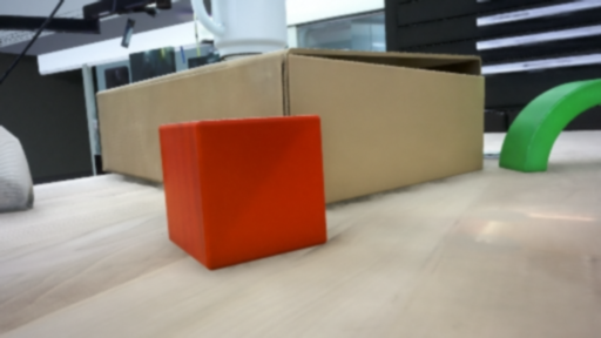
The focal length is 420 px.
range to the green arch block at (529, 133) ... 13.1 in
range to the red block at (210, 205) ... 5.7 in
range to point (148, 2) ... 30.7 in
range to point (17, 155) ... 11.0 in
